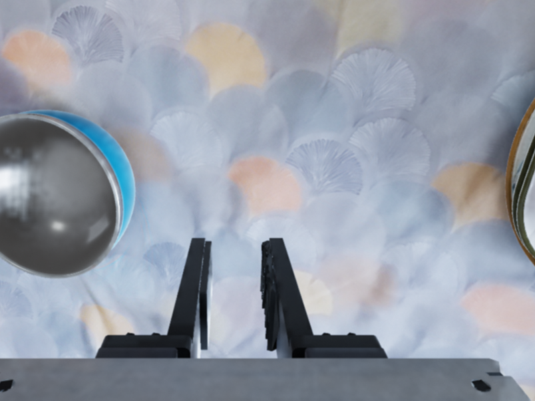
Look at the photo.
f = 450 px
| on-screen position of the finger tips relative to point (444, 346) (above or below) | Above. |
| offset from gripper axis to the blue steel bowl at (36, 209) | Left: 16.4 centimetres / down: 3.2 centimetres. |
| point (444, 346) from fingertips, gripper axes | Right: 16.7 centimetres / down: 13.0 centimetres / forward: 10.4 centimetres. |
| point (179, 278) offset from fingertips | Left: 4.7 centimetres / down: 9.3 centimetres / forward: 14.5 centimetres. |
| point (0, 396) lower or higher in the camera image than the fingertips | Lower. |
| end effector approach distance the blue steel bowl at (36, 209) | 15.2 centimetres. |
